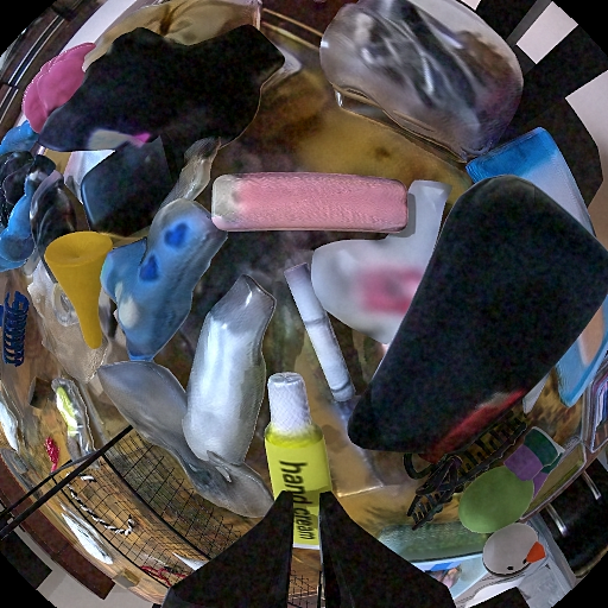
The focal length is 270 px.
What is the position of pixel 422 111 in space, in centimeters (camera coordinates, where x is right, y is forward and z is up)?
(6.3, 10.9, 10.3)

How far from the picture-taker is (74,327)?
0.555ft

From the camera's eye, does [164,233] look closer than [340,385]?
Yes

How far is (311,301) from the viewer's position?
0.137 meters

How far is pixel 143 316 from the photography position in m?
0.125

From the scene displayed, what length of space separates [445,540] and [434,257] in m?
0.262

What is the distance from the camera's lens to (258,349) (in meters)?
0.139

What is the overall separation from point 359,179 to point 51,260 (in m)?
0.169

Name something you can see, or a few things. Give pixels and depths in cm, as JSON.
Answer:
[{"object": "yellow cream tube", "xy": [303, 456], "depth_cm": 7.8}, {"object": "pink rectangular bar", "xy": [347, 201], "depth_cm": 11.5}, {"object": "slim white tube", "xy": [309, 299], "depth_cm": 13.7}, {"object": "black case", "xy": [487, 270], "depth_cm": 6.1}, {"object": "black wire rack", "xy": [95, 455], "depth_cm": 12.1}]

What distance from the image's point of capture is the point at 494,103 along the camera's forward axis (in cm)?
9.3

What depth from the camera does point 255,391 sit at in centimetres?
15.0

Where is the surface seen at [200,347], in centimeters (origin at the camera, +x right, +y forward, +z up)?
(-6.1, 14.8, -2.5)

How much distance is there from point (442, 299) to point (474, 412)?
73 mm

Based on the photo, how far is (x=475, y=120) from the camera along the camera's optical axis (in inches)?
3.95

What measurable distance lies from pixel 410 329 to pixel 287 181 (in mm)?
81

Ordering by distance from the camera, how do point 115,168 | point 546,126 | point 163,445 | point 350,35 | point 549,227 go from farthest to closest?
point 546,126, point 163,445, point 115,168, point 350,35, point 549,227

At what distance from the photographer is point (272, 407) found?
7.9cm

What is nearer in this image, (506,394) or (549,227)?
(549,227)
